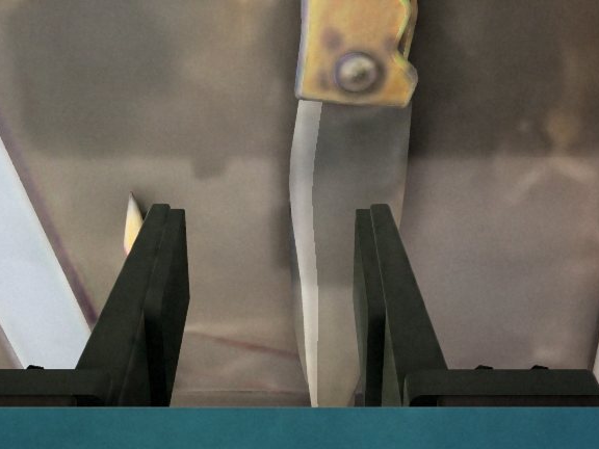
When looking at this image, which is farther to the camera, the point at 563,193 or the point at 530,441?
the point at 563,193

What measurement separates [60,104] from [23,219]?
0.04 m

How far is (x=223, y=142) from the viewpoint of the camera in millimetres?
242

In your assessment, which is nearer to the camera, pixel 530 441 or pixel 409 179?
pixel 530 441

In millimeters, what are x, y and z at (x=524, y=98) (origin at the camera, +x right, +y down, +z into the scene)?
(55, -31, 237)

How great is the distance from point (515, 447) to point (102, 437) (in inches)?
1.95

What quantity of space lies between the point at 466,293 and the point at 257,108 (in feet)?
0.27

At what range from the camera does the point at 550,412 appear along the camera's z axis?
121mm

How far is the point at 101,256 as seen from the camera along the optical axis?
26.1cm

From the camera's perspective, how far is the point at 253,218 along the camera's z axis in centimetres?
25.5

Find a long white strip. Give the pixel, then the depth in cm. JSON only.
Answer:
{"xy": [41, 301], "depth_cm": 26.6}

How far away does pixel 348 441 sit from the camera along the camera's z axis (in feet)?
0.38

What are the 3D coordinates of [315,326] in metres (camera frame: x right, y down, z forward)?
(0.004, 0.028, 0.267)

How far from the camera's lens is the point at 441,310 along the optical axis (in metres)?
0.27

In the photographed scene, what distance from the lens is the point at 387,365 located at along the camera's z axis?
0.535 feet

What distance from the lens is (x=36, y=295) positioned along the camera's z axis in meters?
0.27

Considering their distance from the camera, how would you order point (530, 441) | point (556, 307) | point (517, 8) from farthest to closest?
point (556, 307) > point (517, 8) > point (530, 441)

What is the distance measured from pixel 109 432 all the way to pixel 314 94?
0.403 ft
